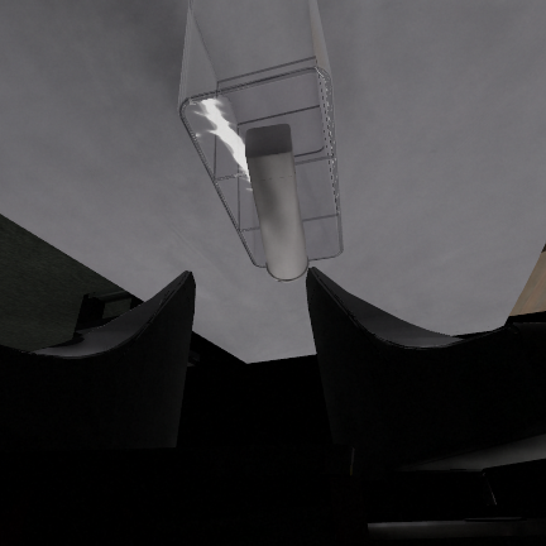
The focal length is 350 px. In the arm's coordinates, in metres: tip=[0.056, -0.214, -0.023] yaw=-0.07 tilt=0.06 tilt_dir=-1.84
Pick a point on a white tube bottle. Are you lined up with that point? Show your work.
White tube bottle: at (288, 248)
Spot straight below the gripper: (249, 185)
Gap right in the image ≈ 0.020 m
Gap up in the image ≈ -0.022 m
Image right, in the arm's axes = (cos(yaw), sin(yaw)) = (cos(-0.07), sin(-0.07)) = (0.998, -0.070)
Image up, in the arm's axes = (-sin(yaw), cos(yaw)) = (0.070, 0.998)
Move = gap right × image right + gap up × image up = 0.020 × (0.998, -0.070) + (-0.022) × (0.070, 0.998) = (0.018, -0.023) m
New position = tip + move = (0.056, -0.214) + (0.018, -0.023) = (0.074, -0.237) m
Distance to move = √(0.018² + (-0.023)²) = 0.029 m
Lined up (within 0.02 m)? 0.029 ≥ 0.02, so no
